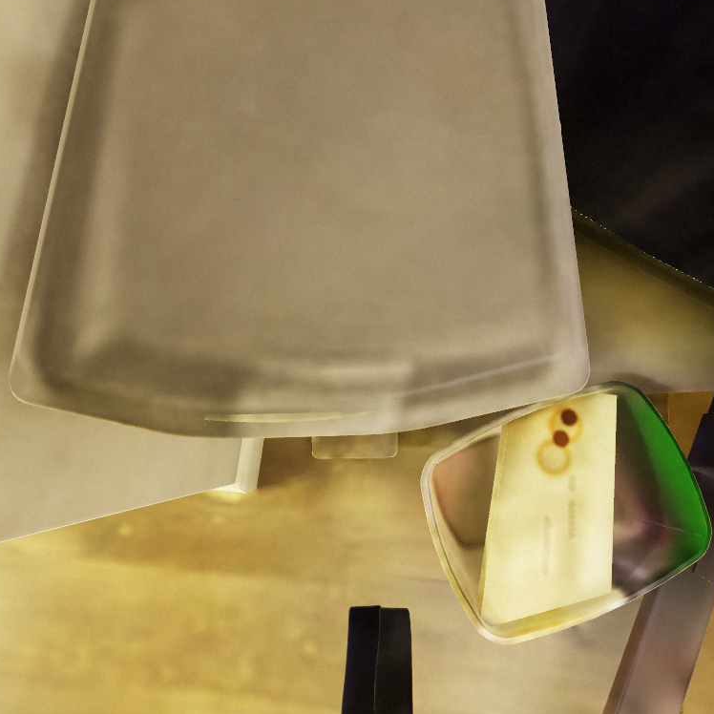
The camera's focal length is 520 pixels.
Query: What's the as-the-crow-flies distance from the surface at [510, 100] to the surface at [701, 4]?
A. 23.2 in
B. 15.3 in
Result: B
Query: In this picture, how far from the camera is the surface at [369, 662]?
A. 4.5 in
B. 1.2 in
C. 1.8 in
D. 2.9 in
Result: A
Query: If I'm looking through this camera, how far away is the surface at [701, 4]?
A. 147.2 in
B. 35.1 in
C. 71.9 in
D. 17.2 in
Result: D
